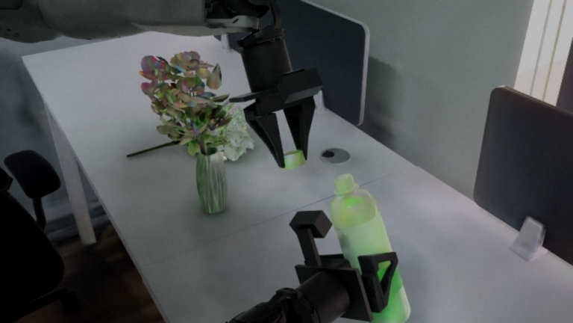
The length of the light green ribbed vase is about 0.13 metres.
The direct distance between the office chair located at x=25, y=262 and the grey grommet cap located at x=340, y=157 works out to 0.81 metres.
Of the light green ribbed vase and the office chair, the one nearer the lens is the light green ribbed vase.
Relative to the camera, the grey grommet cap located at x=340, y=157 sits at a depth of 1.22 metres.
The light green ribbed vase is approximately 0.06 metres in width.
